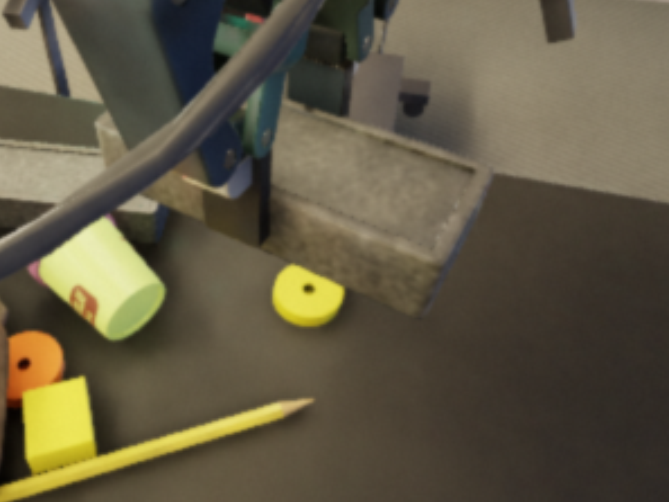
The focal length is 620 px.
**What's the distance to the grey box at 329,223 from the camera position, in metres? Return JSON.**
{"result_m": 0.178}

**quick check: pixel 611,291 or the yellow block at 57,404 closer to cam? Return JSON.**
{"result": "yellow block at 57,404"}

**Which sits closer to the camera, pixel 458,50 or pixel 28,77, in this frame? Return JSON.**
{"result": "pixel 28,77"}

